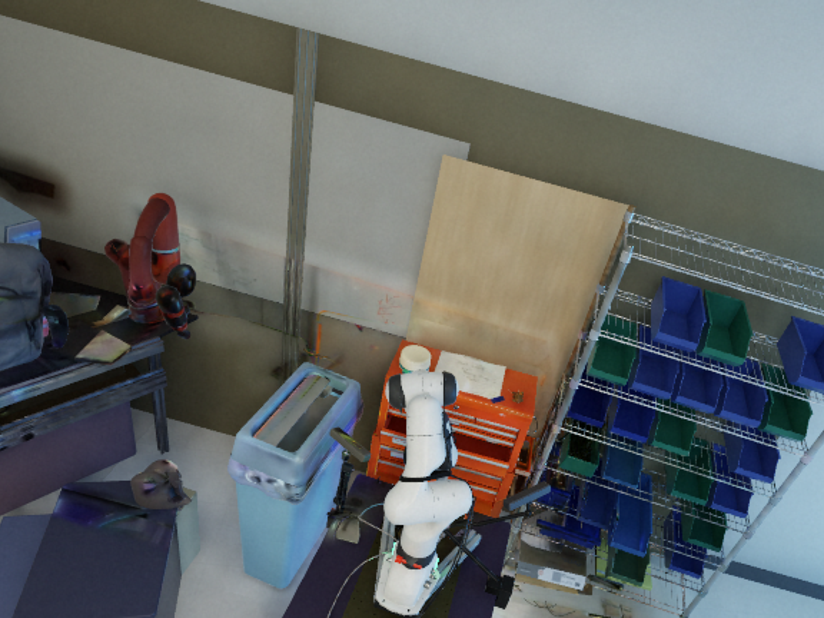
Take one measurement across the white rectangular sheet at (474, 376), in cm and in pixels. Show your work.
Physical size ≈ 27.9 cm
Endpoints: (436, 366), (502, 385)
Apparent size = √((502 - 436)² + (385 - 366)²) = 69 px
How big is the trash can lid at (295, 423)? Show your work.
Physical size ≈ 49.6 cm
Endpoints: (260, 471), (333, 372)
Apparent size = √((333 - 260)² + (471 - 372)²) = 123 px
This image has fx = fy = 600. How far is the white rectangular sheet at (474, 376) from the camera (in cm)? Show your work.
Depth = focal length · physical size / apparent size = 600 · 27.9 / 69 = 242.6 cm
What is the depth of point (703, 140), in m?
2.039
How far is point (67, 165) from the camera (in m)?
2.455
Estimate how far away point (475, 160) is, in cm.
219.4
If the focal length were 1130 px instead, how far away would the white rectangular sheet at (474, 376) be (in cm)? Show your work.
Depth = focal length · physical size / apparent size = 1130 · 27.9 / 69 = 456.9 cm
